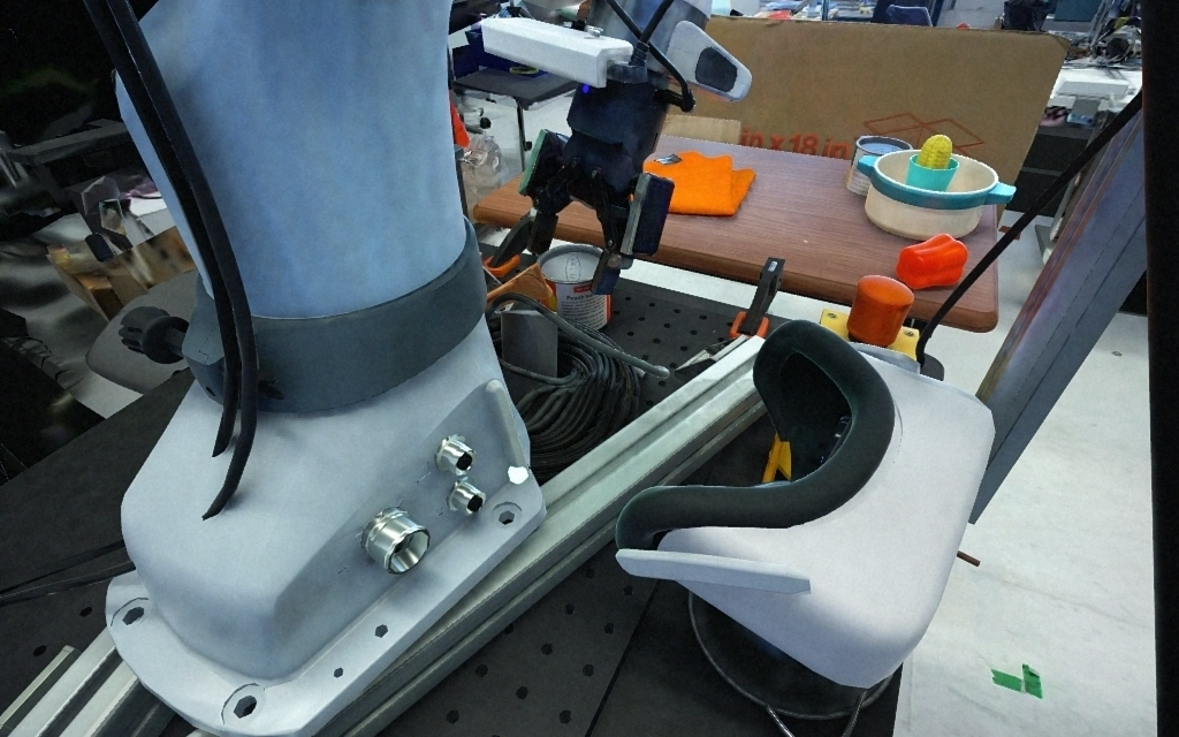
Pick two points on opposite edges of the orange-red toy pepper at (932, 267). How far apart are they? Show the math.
Actual span ≈ 4.6 cm
Edge pixels: (929, 239), (934, 285)
Span in pixels = √((934 - 929)² + (285 - 239)²) = 46 px
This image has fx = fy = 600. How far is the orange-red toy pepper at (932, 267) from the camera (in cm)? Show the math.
Depth = focal length × actual span / span in pixels = 600 × 4.6 / 46 = 60.0 cm
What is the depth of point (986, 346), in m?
1.743
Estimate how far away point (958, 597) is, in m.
1.138
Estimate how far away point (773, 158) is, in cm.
86.3
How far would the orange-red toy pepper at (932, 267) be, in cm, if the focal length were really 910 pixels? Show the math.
Depth = focal length × actual span / span in pixels = 910 × 4.6 / 46 = 91.0 cm
